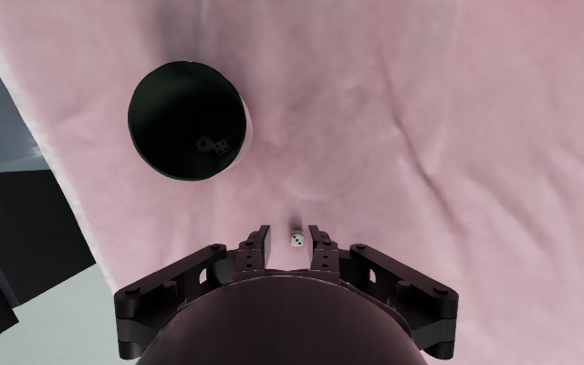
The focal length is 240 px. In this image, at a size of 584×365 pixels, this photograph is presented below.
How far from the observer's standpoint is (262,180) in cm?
23.1

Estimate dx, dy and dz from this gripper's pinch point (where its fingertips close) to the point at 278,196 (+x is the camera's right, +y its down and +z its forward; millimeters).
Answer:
(-10, -30, 49)

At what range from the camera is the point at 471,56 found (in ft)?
0.726

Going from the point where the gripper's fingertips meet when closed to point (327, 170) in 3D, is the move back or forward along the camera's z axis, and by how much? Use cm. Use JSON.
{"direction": "forward", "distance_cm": 4.7}

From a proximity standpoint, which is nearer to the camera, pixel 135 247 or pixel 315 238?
pixel 315 238

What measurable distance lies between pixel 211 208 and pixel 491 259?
27.9 centimetres

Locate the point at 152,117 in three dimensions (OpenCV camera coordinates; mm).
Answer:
(-102, -48, 179)

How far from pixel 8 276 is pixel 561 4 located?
57.9 cm

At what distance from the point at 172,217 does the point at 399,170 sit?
0.723 feet

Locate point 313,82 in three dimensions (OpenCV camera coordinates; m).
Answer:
(0.019, -0.091, 0.222)

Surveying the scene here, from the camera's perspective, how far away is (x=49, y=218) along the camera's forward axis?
0.302 m

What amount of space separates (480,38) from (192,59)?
0.258 meters

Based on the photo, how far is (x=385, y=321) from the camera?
51 millimetres

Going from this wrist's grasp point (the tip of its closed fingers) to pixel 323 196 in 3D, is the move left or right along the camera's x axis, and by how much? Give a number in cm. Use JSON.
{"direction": "right", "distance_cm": 3.2}

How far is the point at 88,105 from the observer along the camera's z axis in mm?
221

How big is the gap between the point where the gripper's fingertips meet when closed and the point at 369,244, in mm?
96

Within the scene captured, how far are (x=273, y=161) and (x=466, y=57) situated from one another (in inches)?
7.83

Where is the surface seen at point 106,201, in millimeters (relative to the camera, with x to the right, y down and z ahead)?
(-176, 18, 231)

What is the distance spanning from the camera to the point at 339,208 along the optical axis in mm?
234

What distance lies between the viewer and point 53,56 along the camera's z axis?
0.218 m

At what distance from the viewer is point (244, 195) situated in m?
0.233

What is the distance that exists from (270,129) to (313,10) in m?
0.109

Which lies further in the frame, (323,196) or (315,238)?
(323,196)

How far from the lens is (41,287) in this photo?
0.874 feet

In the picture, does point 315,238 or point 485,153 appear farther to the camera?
point 485,153
